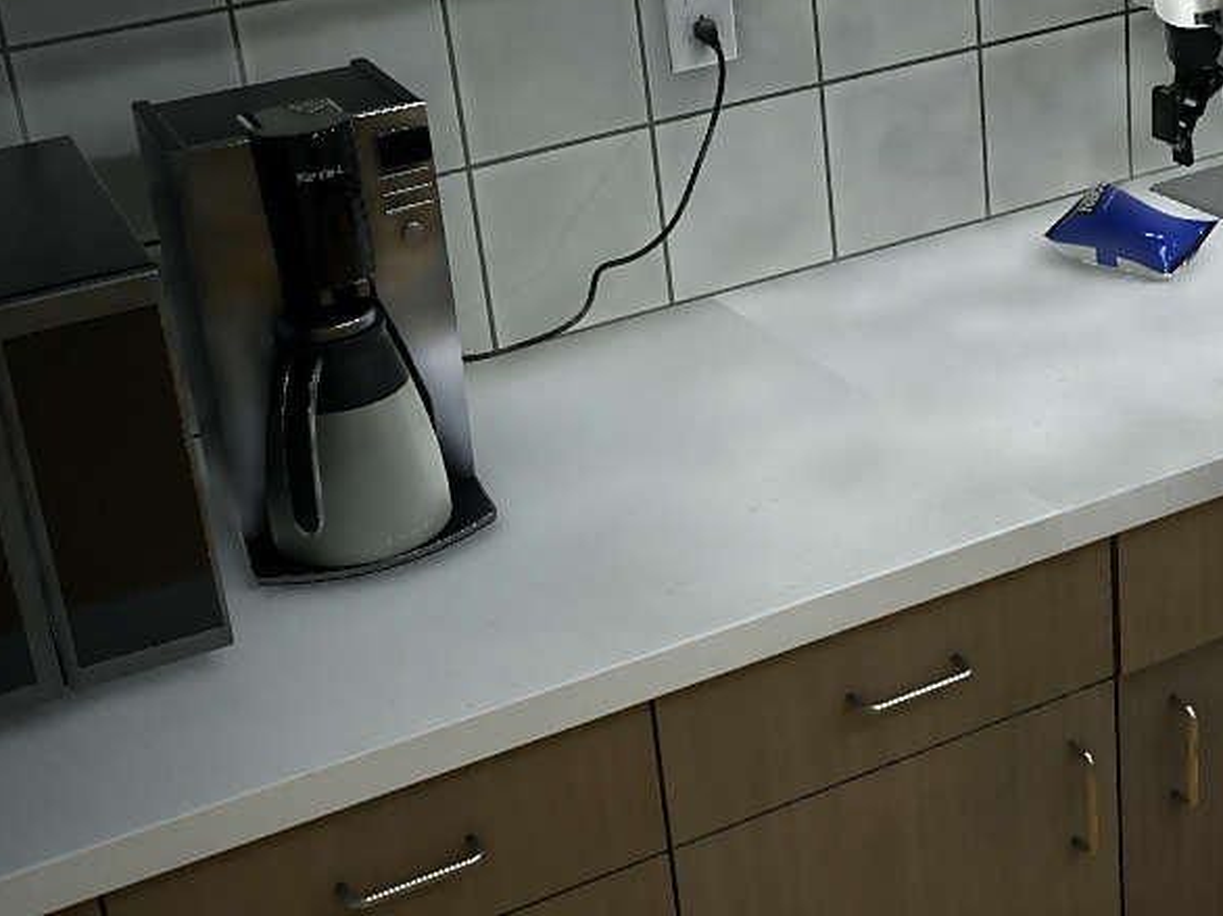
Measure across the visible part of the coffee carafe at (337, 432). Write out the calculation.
True size ≈ 13.5 cm
Edges: (265, 442), (429, 420)
Size in the image = √((429 − 265)² + (442 − 420)²) = 165 px
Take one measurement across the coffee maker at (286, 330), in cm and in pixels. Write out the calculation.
True size ≈ 24.8 cm
Edges: (181, 351), (454, 298)
Size in the image = √((454 − 181)² + (351 − 298)²) = 278 px
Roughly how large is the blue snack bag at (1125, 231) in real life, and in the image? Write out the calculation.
True size ≈ 13.8 cm
Edges: (1068, 212), (1195, 256)
Size in the image = √((1195 − 1068)² + (256 − 212)²) = 134 px
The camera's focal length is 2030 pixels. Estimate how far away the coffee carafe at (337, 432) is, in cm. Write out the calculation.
Depth = focal length × true size ÷ size in the image = 2030 × 13.5 ÷ 165 = 166.1 cm
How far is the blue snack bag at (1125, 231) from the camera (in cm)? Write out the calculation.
Depth = focal length × true size ÷ size in the image = 2030 × 13.8 ÷ 134 = 209.1 cm
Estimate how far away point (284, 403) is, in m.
1.574
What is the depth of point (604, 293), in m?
2.120
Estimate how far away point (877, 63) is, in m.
2.189
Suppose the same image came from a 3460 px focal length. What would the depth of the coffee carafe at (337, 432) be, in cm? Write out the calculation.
Depth = focal length × true size ÷ size in the image = 3460 × 13.5 ÷ 165 = 283.1 cm
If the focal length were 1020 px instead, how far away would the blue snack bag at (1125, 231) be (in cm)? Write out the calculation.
Depth = focal length × true size ÷ size in the image = 1020 × 13.8 ÷ 134 = 105.0 cm
